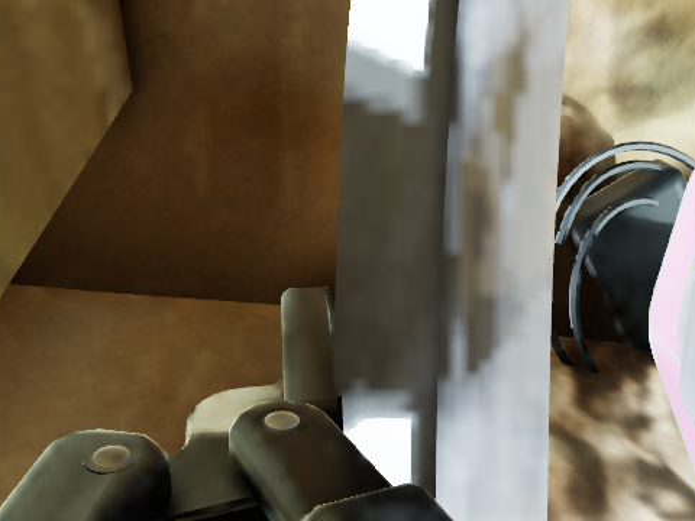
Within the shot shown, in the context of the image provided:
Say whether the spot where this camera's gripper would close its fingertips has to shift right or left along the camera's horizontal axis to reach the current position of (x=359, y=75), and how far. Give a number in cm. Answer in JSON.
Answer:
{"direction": "left", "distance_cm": 2.3}

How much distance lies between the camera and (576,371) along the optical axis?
358 mm

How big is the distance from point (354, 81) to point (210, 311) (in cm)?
24.5

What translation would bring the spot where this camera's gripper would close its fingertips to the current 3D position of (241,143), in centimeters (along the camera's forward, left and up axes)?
(20.6, 6.2, 5.2)

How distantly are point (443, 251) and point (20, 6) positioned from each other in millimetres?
183

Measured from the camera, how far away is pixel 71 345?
32.6 cm

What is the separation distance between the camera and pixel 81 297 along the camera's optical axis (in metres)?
0.349

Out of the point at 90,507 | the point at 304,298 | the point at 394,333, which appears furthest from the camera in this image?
the point at 304,298

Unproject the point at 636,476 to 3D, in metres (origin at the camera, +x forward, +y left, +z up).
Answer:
(0.312, -0.084, -0.063)

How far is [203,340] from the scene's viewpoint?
0.336 metres

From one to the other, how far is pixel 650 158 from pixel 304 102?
127mm

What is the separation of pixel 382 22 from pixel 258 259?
0.959ft

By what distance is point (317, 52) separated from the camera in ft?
1.173

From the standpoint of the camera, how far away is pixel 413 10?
0.369 ft

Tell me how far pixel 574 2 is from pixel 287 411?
0.266m

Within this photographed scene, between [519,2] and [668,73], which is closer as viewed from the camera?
[519,2]

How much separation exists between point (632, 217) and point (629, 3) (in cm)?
7.2

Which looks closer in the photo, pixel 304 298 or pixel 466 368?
pixel 466 368

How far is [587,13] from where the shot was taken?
35.6 cm

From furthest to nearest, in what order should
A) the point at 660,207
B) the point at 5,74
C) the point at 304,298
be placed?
the point at 660,207 > the point at 5,74 > the point at 304,298

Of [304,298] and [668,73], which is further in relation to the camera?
[668,73]

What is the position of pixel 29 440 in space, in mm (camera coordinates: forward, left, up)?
(288, 87, -49)

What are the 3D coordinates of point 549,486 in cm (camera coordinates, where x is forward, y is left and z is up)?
(30.0, -5.6, -6.3)

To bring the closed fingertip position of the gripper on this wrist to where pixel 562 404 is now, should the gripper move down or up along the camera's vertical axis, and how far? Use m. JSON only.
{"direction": "down", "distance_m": 0.034}

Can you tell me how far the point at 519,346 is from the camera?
0.405 ft

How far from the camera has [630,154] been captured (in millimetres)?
386

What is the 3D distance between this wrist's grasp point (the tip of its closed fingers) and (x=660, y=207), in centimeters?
21.1
